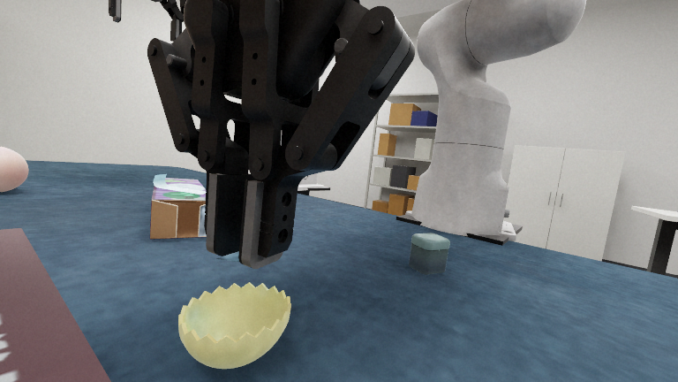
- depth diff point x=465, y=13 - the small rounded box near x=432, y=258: 18.5 cm
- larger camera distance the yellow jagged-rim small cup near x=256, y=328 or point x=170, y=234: point x=170, y=234
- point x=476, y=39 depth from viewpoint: 44.8 cm
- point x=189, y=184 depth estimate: 40.0 cm
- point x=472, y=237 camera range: 44.2 cm
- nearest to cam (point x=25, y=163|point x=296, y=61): point x=296, y=61
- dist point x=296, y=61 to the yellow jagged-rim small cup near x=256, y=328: 12.8 cm
